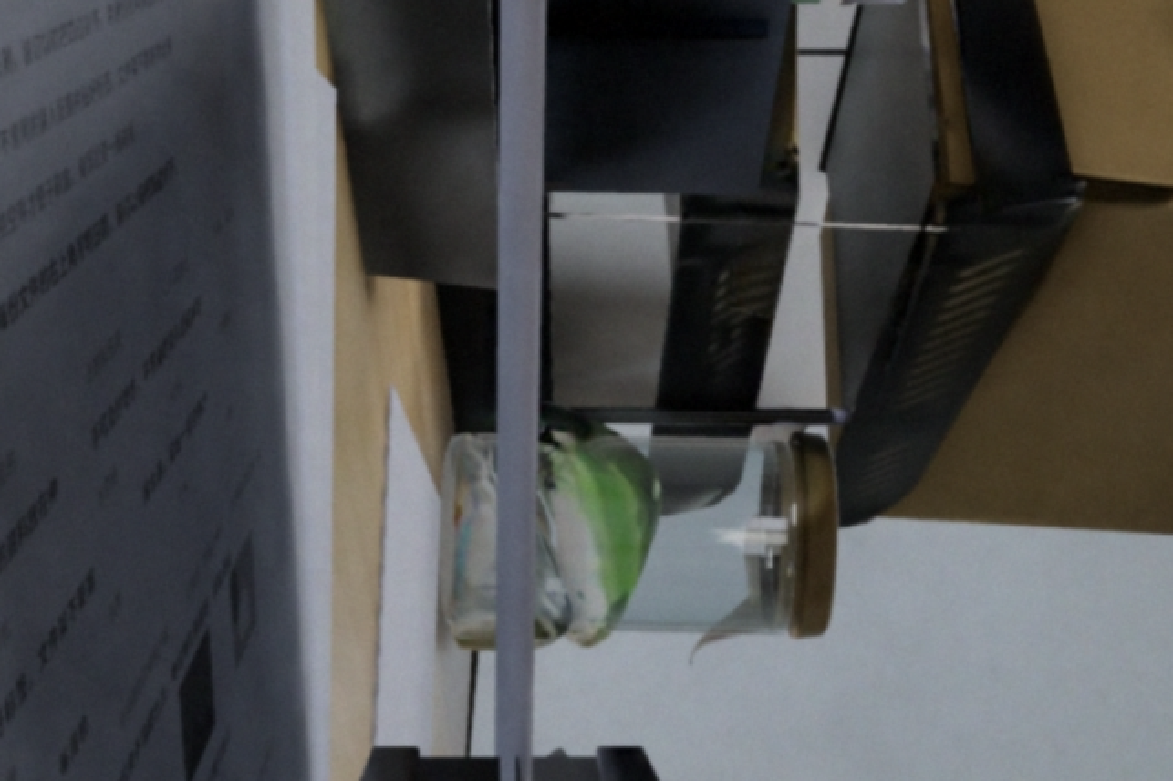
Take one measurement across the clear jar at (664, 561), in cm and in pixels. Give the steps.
True span ≈ 9.8 cm
Endpoints: (663, 633), (667, 436)
Span in the image = sqrt((667 - 663)^2 + (633 - 436)^2) = 197 px
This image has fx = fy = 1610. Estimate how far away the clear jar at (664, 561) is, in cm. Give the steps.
Depth = focal length * true span / span in the image = 1610 * 9.8 / 197 = 80.1 cm
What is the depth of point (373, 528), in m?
0.54
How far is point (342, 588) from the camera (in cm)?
47.6
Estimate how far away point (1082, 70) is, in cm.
71.3
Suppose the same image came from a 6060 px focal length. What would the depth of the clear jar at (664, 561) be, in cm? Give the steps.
Depth = focal length * true span / span in the image = 6060 * 9.8 / 197 = 301.5 cm
